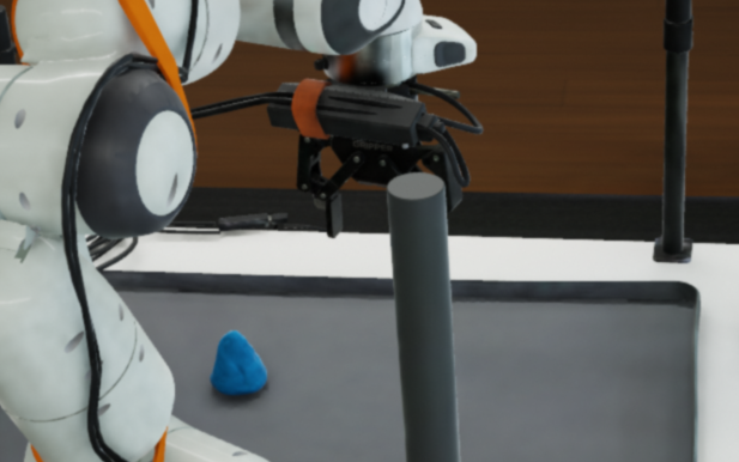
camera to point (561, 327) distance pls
8.0 ft
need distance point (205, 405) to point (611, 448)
1.5 ft
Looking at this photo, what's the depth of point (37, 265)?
4.5 ft
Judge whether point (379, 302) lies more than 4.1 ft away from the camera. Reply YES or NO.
YES
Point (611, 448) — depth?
7.3 ft
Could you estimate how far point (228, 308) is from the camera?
8.3 ft
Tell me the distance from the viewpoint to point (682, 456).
7.3 ft
